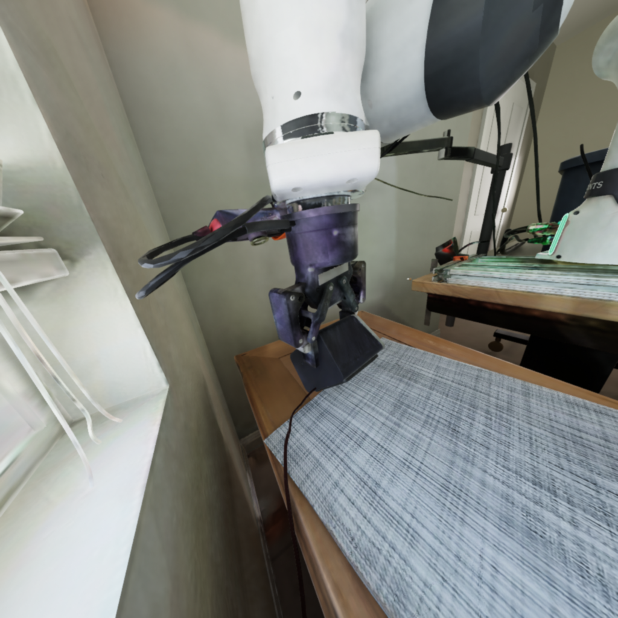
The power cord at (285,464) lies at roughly 18 centimeters from the camera.
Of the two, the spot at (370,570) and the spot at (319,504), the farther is the spot at (319,504).
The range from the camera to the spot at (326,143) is 9 centimeters.
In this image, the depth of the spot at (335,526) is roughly 16 centimeters.
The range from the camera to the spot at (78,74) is 20 centimeters.
